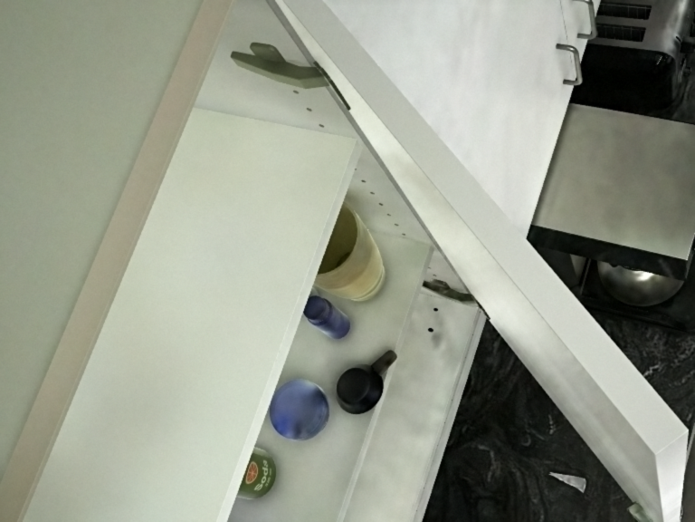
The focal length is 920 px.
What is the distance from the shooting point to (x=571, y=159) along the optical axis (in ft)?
4.775

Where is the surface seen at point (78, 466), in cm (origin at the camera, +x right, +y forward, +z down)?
(-24.3, 82.7, 18.5)

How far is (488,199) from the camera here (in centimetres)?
48.0

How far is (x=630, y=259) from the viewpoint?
1.439 metres

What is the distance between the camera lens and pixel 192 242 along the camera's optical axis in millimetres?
865

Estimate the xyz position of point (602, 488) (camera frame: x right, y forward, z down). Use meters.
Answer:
(0.474, 1.707, 0.424)

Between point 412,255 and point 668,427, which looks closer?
point 668,427

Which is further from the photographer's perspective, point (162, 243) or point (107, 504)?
point (162, 243)

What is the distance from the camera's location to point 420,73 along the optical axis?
2.860 feet

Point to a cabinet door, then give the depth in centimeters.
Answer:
(544, 317), 45.0 centimeters

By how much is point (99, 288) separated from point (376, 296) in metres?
0.596

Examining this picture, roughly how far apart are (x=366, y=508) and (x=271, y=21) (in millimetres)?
829

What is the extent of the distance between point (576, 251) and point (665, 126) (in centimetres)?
23.8

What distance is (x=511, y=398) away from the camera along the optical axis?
71.43 inches

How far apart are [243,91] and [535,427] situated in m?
1.158

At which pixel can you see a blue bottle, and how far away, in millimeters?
[339,323], 1065 millimeters

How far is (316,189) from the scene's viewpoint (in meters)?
0.840

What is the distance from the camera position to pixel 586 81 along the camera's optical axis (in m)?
1.873
